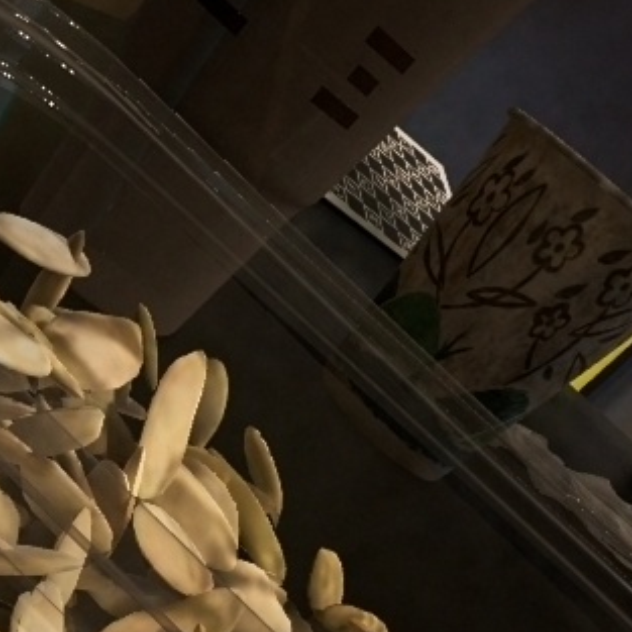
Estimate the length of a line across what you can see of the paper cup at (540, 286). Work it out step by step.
Physical size ≈ 7.3 cm
Edges: (448, 200), (611, 352)
Size in pixels = √((611 − 448)² + (352 − 200)²) = 223 px
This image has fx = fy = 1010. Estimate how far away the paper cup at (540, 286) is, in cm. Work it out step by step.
Depth = focal length × physical size ÷ size in pixels = 1010 × 7.3 ÷ 223 = 33.1 cm
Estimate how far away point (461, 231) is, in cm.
33.6
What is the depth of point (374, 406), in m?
0.349
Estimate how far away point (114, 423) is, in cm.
15.3
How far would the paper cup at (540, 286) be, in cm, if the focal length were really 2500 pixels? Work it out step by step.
Depth = focal length × physical size ÷ size in pixels = 2500 × 7.3 ÷ 223 = 81.8 cm
